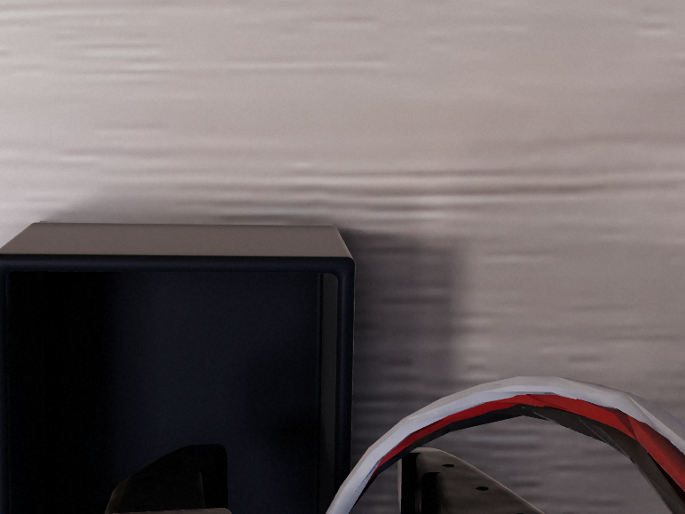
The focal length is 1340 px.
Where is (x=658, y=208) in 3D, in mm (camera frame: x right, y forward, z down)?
(53, 224, -8)

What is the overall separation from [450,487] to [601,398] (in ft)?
0.255

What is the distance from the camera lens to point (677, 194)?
224 millimetres

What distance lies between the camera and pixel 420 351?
225 millimetres

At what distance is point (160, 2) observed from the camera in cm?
21.4

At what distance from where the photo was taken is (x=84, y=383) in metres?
0.220

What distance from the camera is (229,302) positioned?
0.720ft

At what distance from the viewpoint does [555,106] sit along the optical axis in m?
0.221

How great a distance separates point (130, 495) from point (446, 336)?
7.4 centimetres

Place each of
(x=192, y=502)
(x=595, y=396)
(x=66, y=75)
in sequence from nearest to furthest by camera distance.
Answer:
(x=595, y=396) < (x=192, y=502) < (x=66, y=75)

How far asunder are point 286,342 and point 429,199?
0.110 feet

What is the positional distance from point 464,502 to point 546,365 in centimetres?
6.4

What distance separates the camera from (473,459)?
0.750 feet

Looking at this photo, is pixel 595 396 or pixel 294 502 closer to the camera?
pixel 595 396

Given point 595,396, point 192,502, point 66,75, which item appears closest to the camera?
point 595,396

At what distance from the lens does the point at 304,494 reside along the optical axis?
8.87 inches

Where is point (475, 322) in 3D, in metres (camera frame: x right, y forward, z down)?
(0.022, 0.225, 0.011)

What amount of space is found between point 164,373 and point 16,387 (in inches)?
1.32

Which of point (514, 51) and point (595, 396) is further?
point (514, 51)

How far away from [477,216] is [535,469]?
0.147ft

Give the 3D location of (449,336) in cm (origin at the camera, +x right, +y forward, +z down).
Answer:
(1.8, 22.5, 1.3)

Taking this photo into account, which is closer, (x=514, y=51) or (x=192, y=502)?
(x=192, y=502)

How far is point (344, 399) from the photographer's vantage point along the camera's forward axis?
18.7 centimetres
